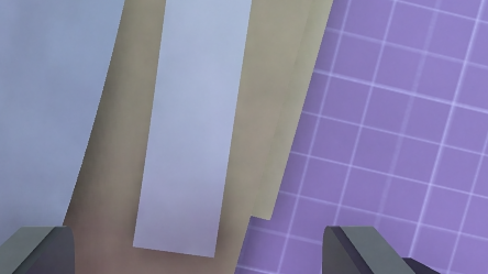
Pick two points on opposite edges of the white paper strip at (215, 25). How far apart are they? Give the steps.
Real size ≈ 1.9 cm
Edges: (163, 18), (247, 30)
Apparent size = √((247 - 163)² + (30 - 18)²) = 85 px
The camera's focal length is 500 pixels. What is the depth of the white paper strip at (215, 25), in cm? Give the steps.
Distance = focal length · real size / apparent size = 500 · 1.9 / 85 = 11.2 cm
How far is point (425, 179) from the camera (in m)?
0.120
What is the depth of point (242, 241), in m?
0.117
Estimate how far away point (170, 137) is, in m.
0.113
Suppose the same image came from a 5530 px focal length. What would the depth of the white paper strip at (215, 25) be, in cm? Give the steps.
Distance = focal length · real size / apparent size = 5530 · 1.9 / 85 = 123.6 cm
